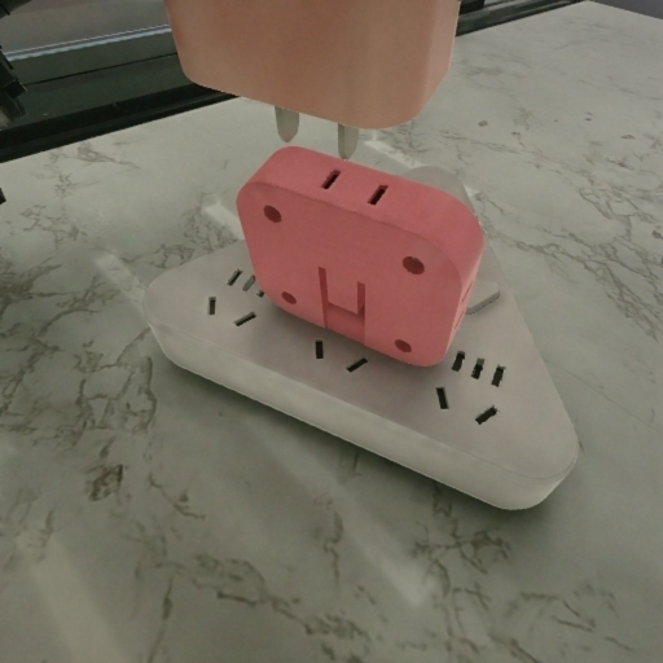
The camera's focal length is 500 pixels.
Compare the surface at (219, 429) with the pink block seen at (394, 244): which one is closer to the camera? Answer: The pink block seen at (394, 244) is nearer the lens.
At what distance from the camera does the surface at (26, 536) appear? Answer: Approximately 0.150 m.
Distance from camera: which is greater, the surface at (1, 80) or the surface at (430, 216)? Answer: That's the surface at (1, 80).
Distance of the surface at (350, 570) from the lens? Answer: It's 0.148 m away.
